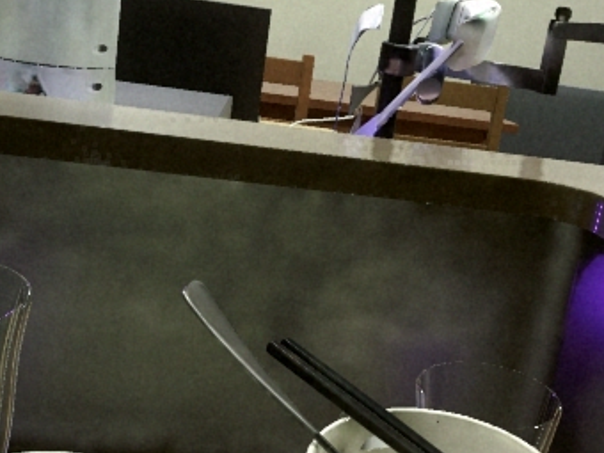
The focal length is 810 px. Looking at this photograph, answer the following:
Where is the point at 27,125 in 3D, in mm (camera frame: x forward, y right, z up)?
(427, -143, 53)

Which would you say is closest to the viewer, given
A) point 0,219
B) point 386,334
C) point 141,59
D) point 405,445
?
point 405,445

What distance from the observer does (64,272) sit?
18.05 inches

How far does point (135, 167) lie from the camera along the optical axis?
43.6cm

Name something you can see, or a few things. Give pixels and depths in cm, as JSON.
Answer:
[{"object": "black chopsticks", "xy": [357, 391], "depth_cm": 39.5}, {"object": "white gadget", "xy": [462, 32], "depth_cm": 85.1}]

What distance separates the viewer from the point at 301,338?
1.563 feet

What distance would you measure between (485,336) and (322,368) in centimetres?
12.0

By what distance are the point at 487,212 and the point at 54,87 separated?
416 millimetres

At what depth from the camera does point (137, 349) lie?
0.471 m

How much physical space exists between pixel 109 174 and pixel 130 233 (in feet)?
0.113

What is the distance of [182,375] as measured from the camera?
1.561 feet

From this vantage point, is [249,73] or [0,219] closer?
[0,219]

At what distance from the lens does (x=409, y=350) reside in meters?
0.483

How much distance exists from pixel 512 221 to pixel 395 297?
81 mm

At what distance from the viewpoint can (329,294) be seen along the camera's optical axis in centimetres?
47.2

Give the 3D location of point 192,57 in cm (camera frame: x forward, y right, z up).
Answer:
(145.0, -19.5, 30.1)

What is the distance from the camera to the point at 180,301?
46.7cm

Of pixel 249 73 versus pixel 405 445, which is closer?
pixel 405 445
